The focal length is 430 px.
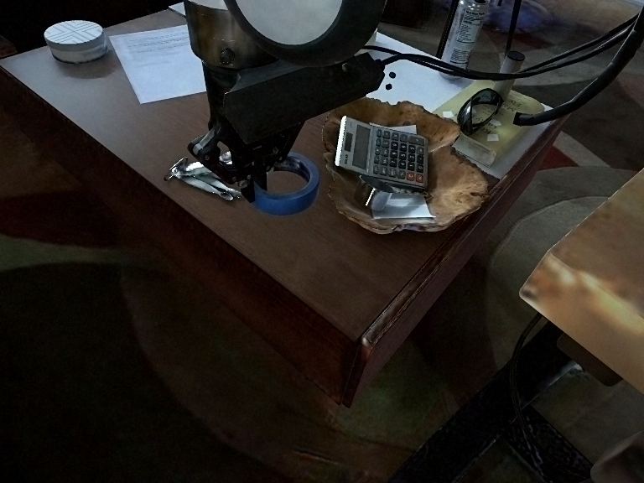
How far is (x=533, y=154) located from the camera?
73.7 cm

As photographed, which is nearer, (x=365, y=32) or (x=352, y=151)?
(x=365, y=32)

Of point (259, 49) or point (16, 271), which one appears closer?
point (259, 49)

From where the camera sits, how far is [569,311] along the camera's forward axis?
0.200 m

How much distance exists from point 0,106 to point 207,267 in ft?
2.379

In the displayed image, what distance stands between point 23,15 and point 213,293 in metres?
1.017

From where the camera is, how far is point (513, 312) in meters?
1.020

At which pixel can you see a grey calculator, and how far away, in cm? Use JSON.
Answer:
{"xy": [370, 147], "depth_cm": 65.7}

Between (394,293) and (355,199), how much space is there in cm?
14.3

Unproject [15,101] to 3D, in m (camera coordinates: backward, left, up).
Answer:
(-0.870, 0.623, 0.284)

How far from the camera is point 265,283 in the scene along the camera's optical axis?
1.841ft

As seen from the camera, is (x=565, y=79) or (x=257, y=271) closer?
(x=257, y=271)

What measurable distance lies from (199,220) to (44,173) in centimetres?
87.8

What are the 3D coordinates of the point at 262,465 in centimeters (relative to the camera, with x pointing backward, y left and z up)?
(-76.3, 10.5, -40.0)

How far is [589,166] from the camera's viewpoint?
1423 mm

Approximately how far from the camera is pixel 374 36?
3.098 feet

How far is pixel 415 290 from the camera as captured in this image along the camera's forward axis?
526 millimetres

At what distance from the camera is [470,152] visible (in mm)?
729
